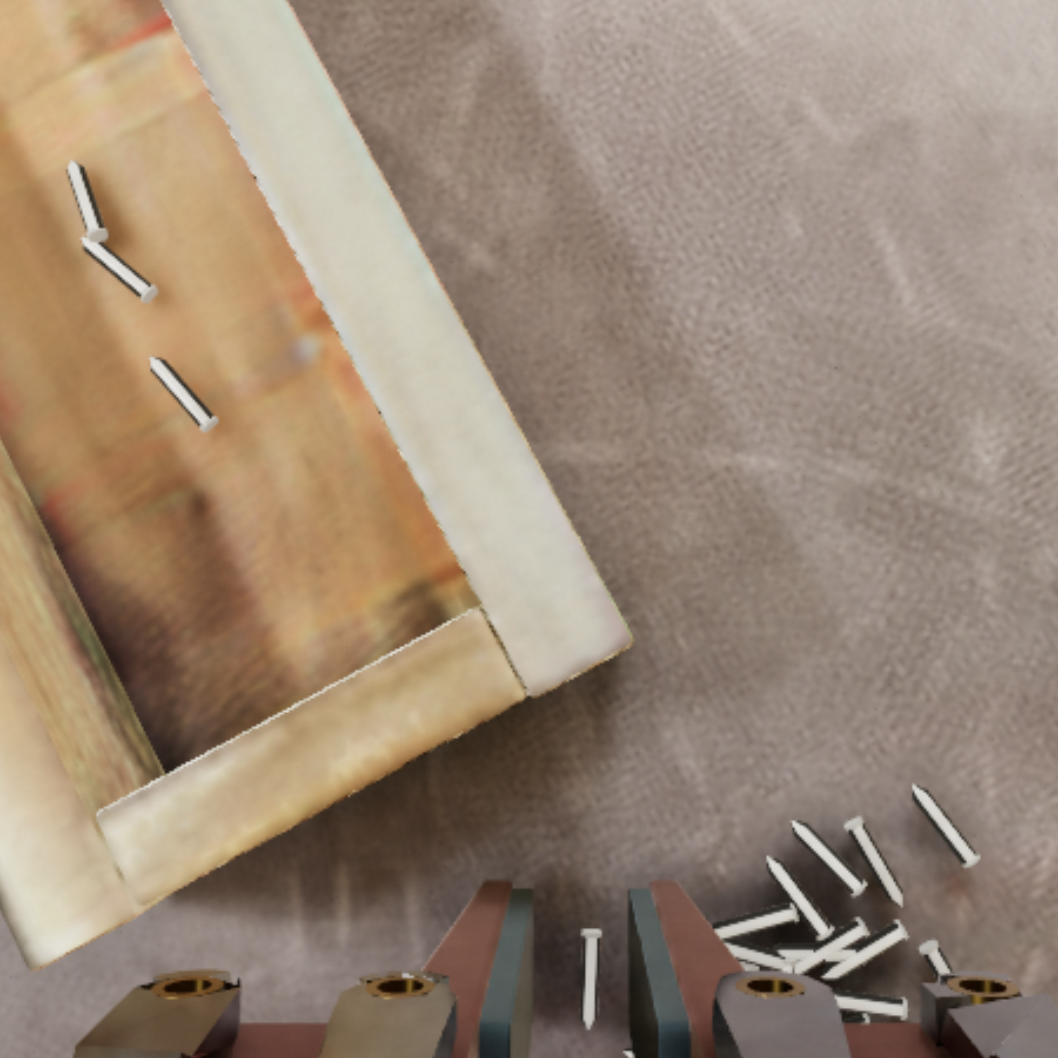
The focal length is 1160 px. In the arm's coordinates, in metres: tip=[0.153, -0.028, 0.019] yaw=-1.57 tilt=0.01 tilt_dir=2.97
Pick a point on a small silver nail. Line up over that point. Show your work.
Small silver nail: pixel (588, 953)
Spot straight below the gripper: (580, 939)
Offset right in the image ≈ 0.002 m
Offset up in the image ≈ -0.001 m
Image right, in the arm's axes = (cos(yaw), sin(yaw)) = (cos(-1.57), sin(-1.57)) = (0.001, -1.000)
Image up, in the arm's axes = (-sin(yaw), cos(yaw)) = (1.000, 0.001)
Move = offset right × image right + offset up × image up = 0.002 × (0.001, -1.000) + (-0.001) × (1.000, 0.001) = (-0.001, -0.002) m
Target = tip + move = (0.153, -0.028) + (-0.001, -0.002) = (0.152, -0.030) m
Distance to move = √((-0.001)² + (-0.002)²) = 0.002 m
Lined up before the move (within 0.02 m)? 0.002 < 0.02, so yes
